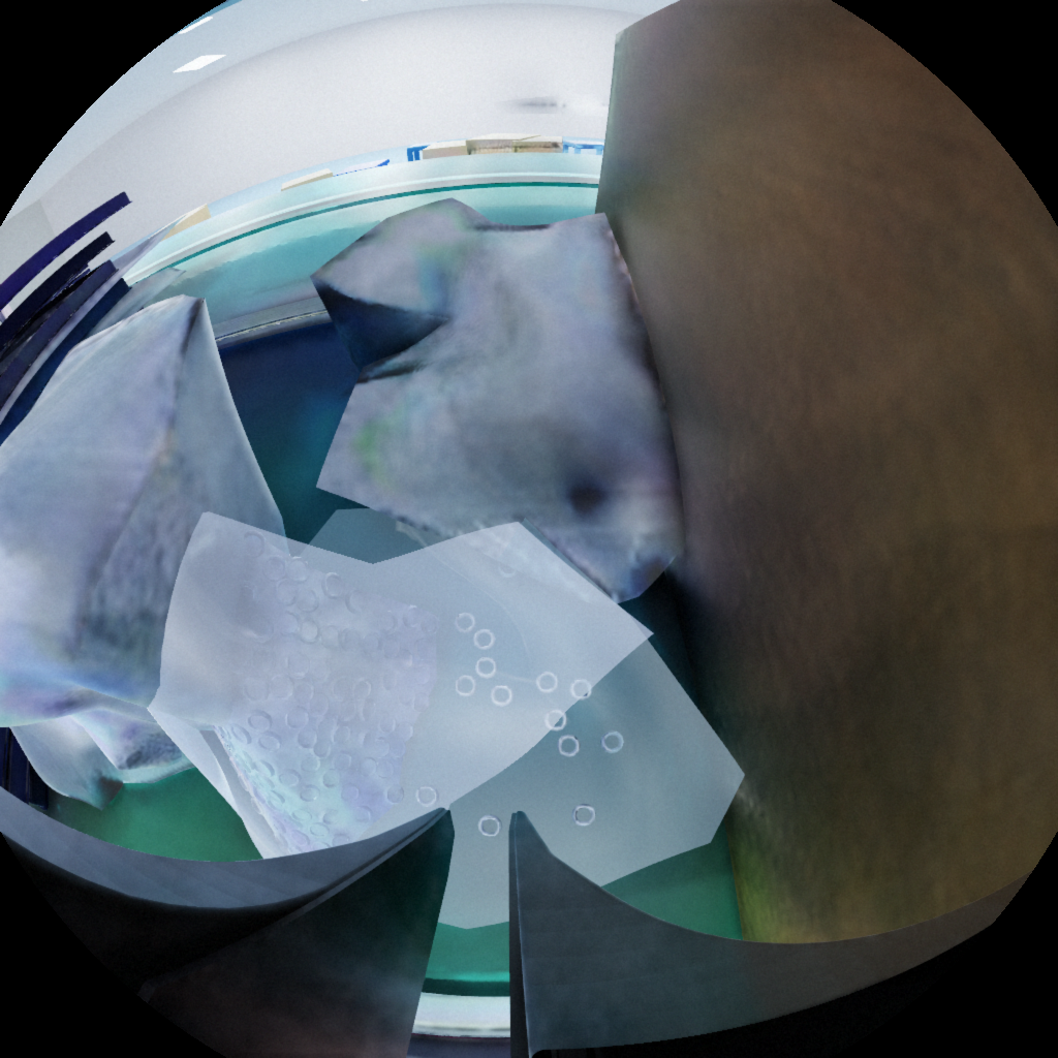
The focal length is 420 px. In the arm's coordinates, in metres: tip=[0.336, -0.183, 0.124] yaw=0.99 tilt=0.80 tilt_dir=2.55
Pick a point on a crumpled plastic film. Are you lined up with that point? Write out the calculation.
Crumpled plastic film: at (439, 333)
Going straight down, the gripper lands at: (494, 804)
Offset right in the image ~ -0.029 m
Offset up in the image ~ 0.189 m
Image right, in the arm's axes = (cos(yaw), sin(yaw)) = (cos(0.99), sin(0.99)) = (0.549, 0.836)
Image up, in the arm's axes = (-sin(yaw), cos(yaw)) = (-0.836, 0.549)
Move = offset right * image right + offset up * image up = -0.029 * (0.549, 0.836) + 0.189 * (-0.836, 0.549) = (-0.174, 0.080) m
Target = tip + move = (0.336, -0.183) + (-0.174, 0.080) = (0.162, -0.103) m
Distance to move = sqrt((-0.174)**2 + 0.080**2) = 0.192 m
Lined up (within 0.02 m)? 0.192 >= 0.02, so no
